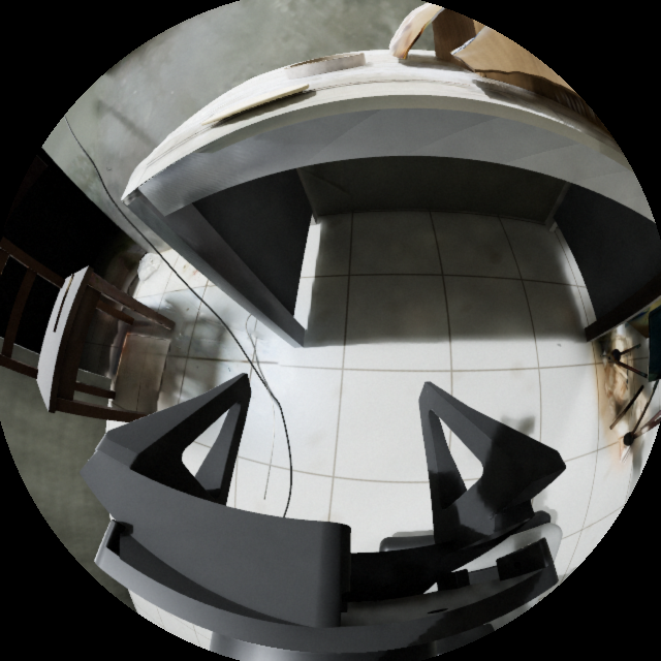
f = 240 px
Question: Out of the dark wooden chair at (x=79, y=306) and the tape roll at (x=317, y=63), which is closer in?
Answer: the tape roll

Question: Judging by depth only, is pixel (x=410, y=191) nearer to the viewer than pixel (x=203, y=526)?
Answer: no

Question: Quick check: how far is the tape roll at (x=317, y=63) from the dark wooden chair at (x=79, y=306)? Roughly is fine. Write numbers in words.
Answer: eighty-six centimetres

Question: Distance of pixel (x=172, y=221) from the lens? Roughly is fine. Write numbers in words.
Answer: twenty-four centimetres

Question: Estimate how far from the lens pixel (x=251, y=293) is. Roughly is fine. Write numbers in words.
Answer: forty-four centimetres

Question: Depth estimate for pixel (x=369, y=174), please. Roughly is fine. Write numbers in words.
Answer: sixty-nine centimetres

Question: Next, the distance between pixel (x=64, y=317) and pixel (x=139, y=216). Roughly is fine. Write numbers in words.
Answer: sixty-five centimetres

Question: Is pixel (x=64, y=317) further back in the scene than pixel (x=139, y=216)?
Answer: yes

